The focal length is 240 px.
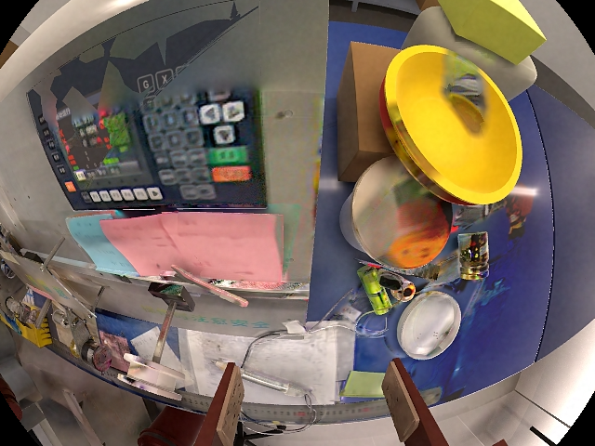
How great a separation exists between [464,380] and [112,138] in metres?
0.55

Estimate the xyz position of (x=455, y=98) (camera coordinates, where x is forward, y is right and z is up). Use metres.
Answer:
(0.169, 0.152, 0.120)

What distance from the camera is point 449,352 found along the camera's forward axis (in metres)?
0.28

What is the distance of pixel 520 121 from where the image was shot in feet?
0.99

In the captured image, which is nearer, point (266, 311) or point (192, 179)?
point (192, 179)

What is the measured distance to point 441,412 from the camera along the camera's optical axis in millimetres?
981

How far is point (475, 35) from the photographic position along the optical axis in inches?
5.71

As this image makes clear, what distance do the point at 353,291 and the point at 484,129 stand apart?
24.3 cm

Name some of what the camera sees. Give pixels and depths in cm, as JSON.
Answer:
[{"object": "thin pinkish bar", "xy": [192, 279], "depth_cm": 16.4}, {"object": "white round bowl", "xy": [436, 319], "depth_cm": 28.3}, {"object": "white reel", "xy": [148, 369], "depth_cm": 11.3}]

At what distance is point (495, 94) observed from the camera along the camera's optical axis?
0.452 ft

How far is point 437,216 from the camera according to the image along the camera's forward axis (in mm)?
183

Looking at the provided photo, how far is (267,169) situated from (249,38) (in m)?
0.06

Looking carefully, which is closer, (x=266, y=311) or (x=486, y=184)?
(x=486, y=184)

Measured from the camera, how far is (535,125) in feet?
0.99

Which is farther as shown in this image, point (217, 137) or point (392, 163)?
point (392, 163)

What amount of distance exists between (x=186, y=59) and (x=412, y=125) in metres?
0.18

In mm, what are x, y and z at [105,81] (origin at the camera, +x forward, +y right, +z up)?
(76, -98, 73)

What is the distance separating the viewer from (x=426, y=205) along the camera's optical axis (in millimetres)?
183
